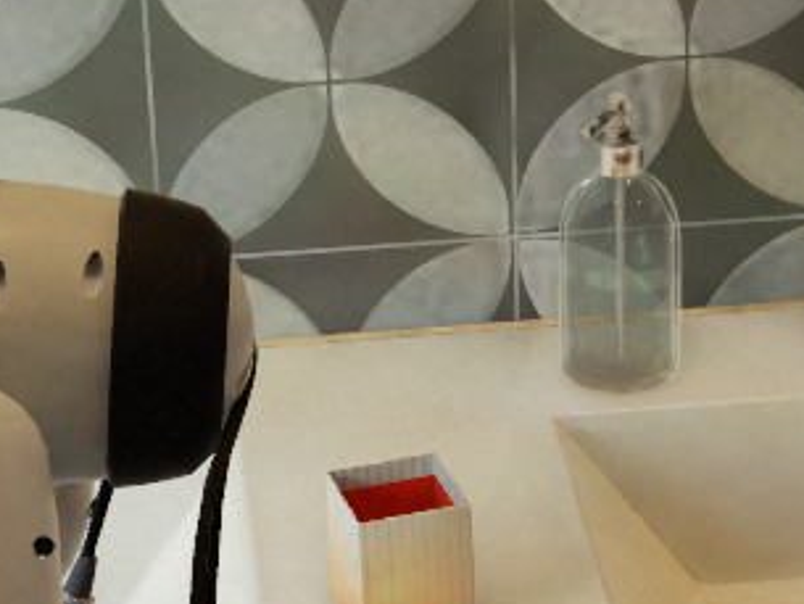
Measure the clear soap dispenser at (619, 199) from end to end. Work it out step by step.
True size ≈ 18.7 cm
Endpoints: (619, 92), (619, 392)
Apparent size = 392 - 92 = 300 px
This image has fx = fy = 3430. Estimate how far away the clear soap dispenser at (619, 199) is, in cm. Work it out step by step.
Distance from the camera = focal length × true size / apparent size = 3430 × 18.7 / 300 = 213.8 cm
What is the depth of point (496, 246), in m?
2.182
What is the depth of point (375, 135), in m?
2.139
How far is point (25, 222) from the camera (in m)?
1.149
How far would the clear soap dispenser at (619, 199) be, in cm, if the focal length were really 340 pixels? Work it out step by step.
Distance from the camera = focal length × true size / apparent size = 340 × 18.7 / 300 = 21.2 cm
